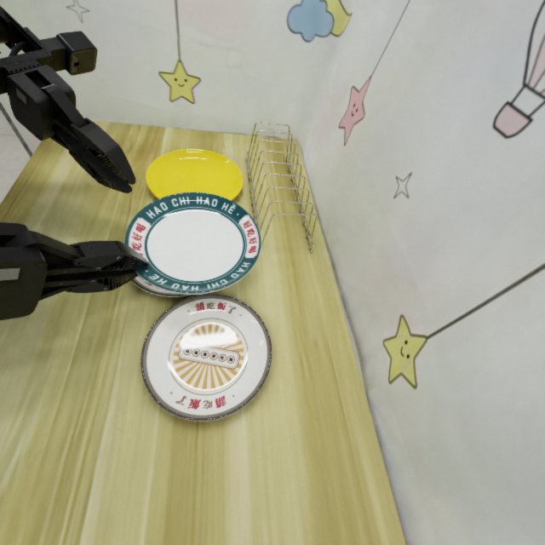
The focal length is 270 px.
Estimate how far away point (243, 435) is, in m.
0.347
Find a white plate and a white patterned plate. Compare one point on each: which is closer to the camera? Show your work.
White plate: at (223, 231), depth ≈ 45.0 cm
White patterned plate: at (215, 366), depth ≈ 38.5 cm
Comparison: 38.5 < 45.0
Closer: white patterned plate
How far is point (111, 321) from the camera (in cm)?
40.1
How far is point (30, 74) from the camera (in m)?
0.349
